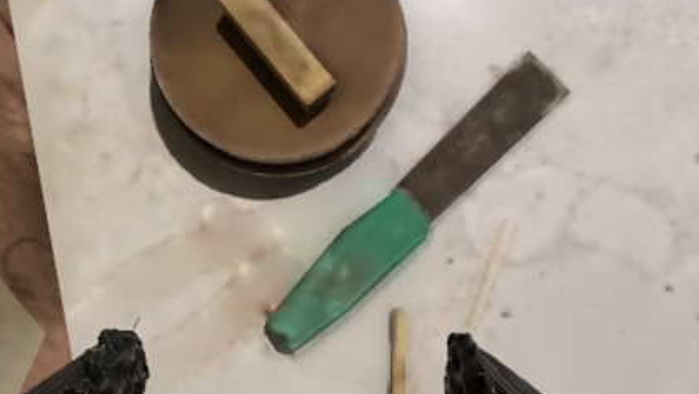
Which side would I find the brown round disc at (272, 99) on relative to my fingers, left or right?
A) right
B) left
B
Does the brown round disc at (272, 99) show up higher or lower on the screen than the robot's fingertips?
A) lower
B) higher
B
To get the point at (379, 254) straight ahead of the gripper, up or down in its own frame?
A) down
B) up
A
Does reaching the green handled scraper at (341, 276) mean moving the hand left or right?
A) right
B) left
A
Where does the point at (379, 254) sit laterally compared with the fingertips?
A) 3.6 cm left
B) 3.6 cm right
B
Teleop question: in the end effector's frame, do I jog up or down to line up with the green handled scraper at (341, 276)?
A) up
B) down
B
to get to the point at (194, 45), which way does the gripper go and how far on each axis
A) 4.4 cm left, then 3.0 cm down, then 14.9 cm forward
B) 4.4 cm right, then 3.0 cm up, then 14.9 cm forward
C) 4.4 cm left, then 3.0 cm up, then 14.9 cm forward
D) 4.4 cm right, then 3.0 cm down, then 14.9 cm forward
C
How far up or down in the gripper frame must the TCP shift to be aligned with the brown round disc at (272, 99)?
1.0 cm up.
